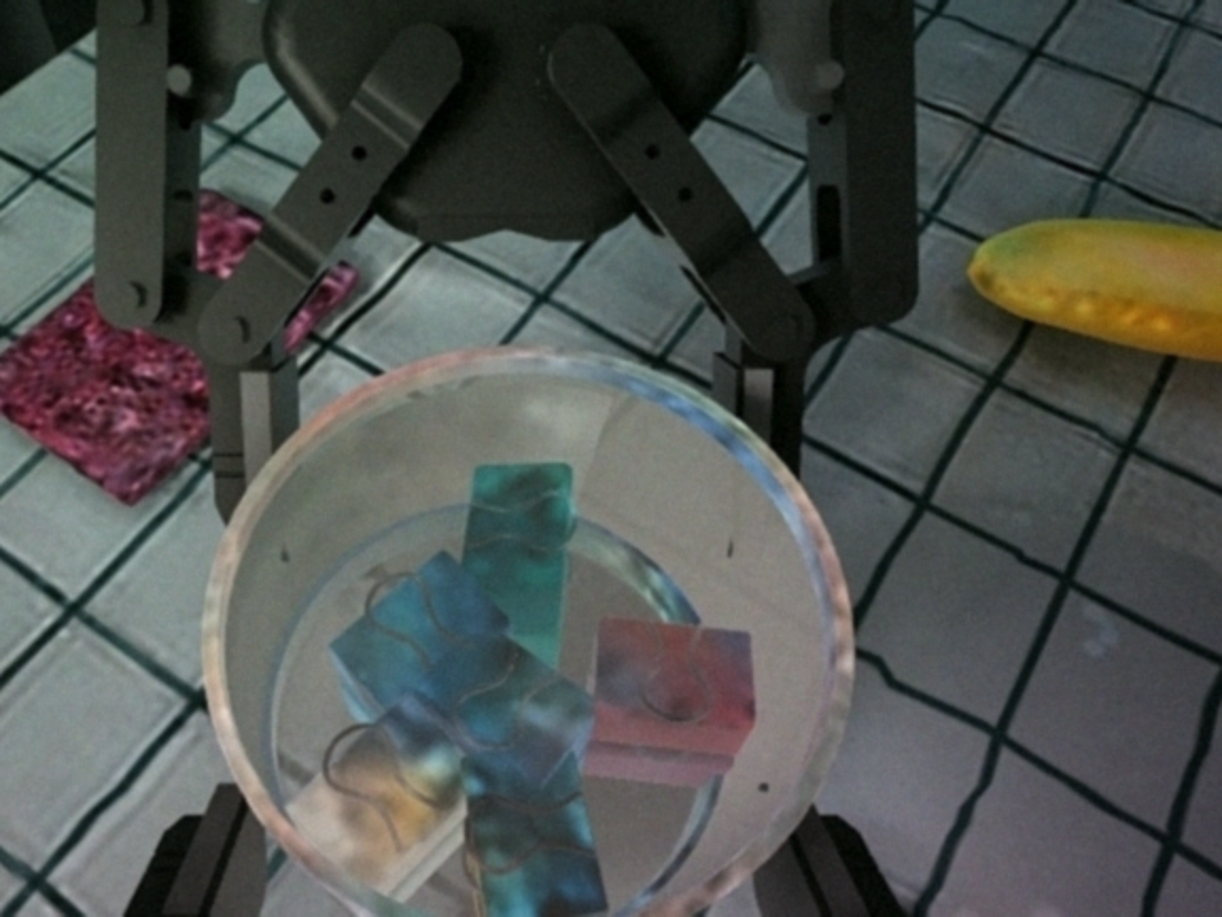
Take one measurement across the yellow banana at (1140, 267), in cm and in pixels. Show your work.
Physical size ≈ 3.3 cm
Edges: (1133, 345), (1144, 223)
Size in pixels = √((1144 − 1133)² + (345 − 223)²) = 122 px
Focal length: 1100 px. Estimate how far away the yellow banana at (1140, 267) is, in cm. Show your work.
Distance = focal length × physical size ÷ size in pixels = 1100 × 3.3 ÷ 122 = 29.8 cm
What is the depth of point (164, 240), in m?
0.194
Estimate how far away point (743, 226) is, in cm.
18.9
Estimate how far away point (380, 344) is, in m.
0.304
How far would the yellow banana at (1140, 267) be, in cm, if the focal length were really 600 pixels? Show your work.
Distance = focal length × physical size ÷ size in pixels = 600 × 3.3 ÷ 122 = 16.2 cm
